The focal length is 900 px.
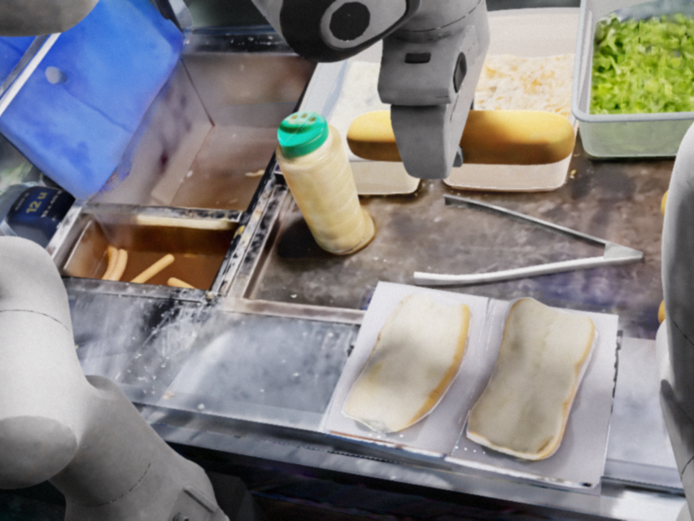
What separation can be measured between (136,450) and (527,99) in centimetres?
77.9

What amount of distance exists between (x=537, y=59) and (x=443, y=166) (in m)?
0.696

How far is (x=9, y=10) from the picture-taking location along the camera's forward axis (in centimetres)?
56.6

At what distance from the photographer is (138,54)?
1.541m

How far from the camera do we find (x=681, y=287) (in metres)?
0.407

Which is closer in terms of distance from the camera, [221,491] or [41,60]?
[221,491]

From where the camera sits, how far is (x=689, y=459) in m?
0.566

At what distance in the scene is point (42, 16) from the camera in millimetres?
581

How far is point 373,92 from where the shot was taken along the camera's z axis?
1444 mm

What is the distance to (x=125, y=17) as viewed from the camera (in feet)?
5.031

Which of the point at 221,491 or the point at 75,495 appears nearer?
the point at 75,495

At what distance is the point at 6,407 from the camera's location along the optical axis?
0.696 metres

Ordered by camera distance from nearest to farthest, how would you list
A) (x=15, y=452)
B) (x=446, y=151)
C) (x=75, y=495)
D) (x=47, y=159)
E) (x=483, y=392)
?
(x=15, y=452)
(x=446, y=151)
(x=75, y=495)
(x=483, y=392)
(x=47, y=159)

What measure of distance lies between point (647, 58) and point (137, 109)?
81.0cm

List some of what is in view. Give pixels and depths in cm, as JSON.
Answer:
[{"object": "pale yellow bottle", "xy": [331, 199], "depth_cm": 117.0}, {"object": "bread roll", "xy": [512, 133], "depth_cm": 83.3}, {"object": "white paper sheet", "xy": [429, 434], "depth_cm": 100.7}, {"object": "opened pale roll", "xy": [398, 363], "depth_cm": 106.2}, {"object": "blue rectangular sheet", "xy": [101, 100], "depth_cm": 146.4}]

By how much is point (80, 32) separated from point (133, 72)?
0.370 ft

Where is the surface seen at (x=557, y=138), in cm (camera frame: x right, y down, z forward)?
(19.1, -11.0, 82.3)

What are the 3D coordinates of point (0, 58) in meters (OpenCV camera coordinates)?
(-0.517, -0.302, 1.334)
